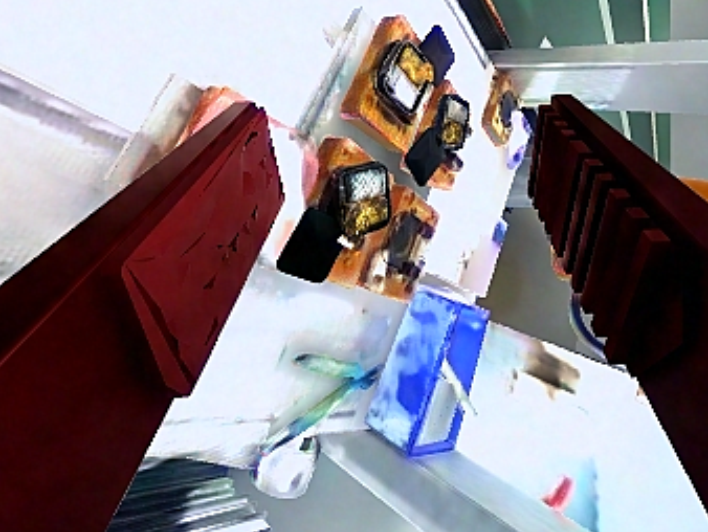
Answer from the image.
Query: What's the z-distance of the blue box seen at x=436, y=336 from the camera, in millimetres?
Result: About 437 mm.
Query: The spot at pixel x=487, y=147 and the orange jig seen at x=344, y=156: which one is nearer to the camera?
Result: The orange jig seen at x=344, y=156.
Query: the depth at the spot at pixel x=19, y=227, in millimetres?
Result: About 218 mm.
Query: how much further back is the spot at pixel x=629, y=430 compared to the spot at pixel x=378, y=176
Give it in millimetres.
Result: About 200 mm.
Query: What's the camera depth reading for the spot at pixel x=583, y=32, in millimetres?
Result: About 633 mm.
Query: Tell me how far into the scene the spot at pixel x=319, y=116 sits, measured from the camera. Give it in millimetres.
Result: About 256 mm.
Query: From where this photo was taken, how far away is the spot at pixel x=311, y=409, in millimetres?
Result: About 394 mm.
